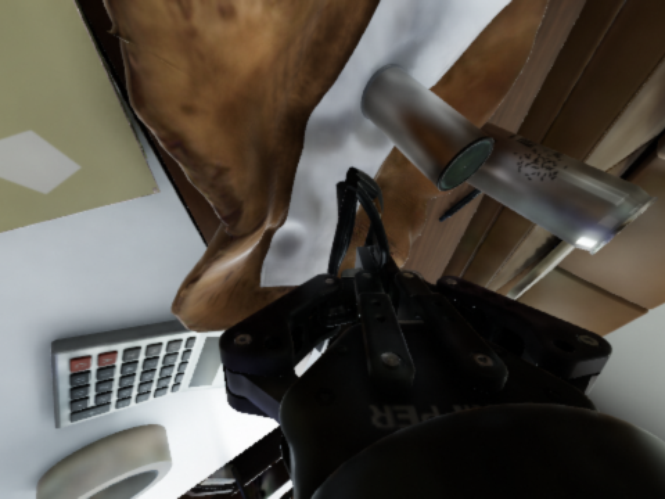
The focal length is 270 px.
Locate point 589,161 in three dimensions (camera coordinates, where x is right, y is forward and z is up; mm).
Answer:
(630, 665, 217)

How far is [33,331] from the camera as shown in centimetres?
16.1

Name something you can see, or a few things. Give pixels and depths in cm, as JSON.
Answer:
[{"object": "silver metal cylinder", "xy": [559, 208], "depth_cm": 20.9}]

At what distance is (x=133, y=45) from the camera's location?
73 millimetres

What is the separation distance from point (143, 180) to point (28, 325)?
0.13 metres

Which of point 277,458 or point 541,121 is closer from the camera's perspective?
point 541,121

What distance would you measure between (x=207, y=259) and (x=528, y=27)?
23.8 centimetres

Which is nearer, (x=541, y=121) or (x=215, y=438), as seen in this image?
(x=215, y=438)

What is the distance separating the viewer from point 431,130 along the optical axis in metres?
0.14

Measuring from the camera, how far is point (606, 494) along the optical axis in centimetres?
3.0

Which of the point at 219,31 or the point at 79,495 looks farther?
the point at 79,495

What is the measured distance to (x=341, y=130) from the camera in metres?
0.17

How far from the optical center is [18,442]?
0.697 ft

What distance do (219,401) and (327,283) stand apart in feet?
1.18

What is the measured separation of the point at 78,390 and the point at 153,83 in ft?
0.76

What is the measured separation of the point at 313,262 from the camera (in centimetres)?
21.8

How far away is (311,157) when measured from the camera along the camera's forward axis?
0.538 ft

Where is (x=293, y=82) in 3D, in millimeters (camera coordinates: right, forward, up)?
(-20, 135, 84)
